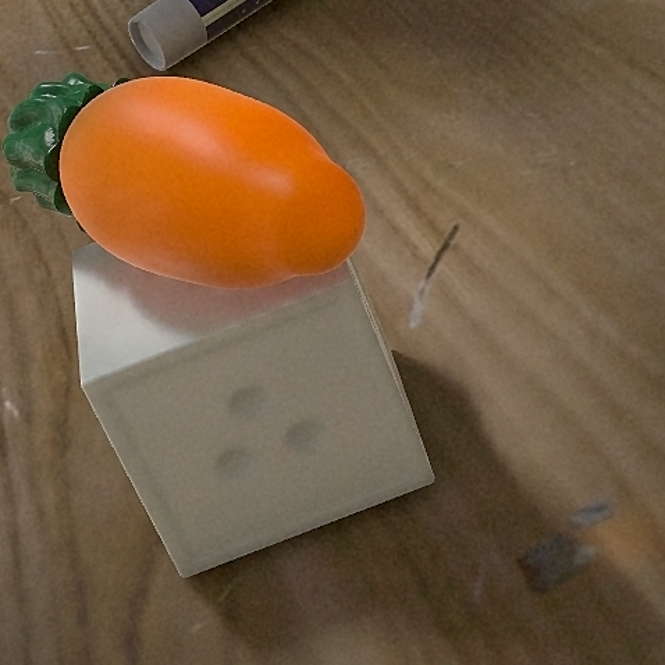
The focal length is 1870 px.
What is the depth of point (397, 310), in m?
0.423
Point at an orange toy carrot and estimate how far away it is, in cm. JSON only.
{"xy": [199, 143], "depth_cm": 32.9}
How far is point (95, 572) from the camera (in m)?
0.383
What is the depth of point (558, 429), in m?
0.368
